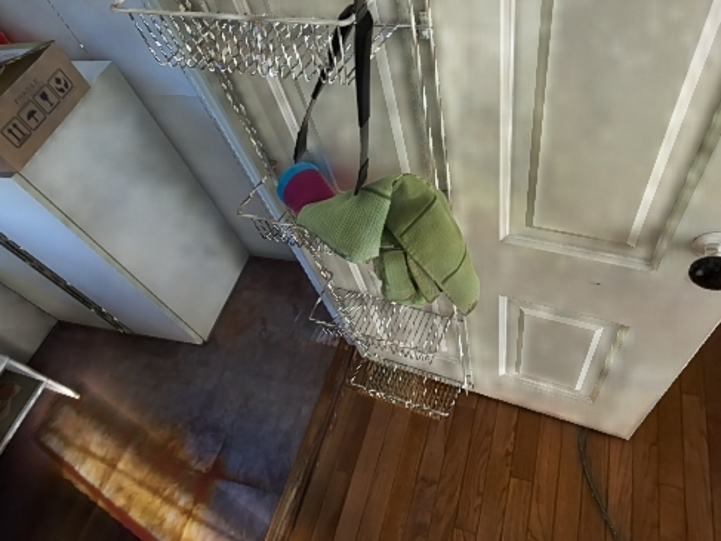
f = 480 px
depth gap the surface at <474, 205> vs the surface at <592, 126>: 18 cm.
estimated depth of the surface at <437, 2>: 48 cm.
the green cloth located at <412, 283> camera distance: 65 cm.
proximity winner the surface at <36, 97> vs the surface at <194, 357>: The surface at <36, 97>.
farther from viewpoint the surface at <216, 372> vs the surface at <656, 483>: The surface at <216, 372>.
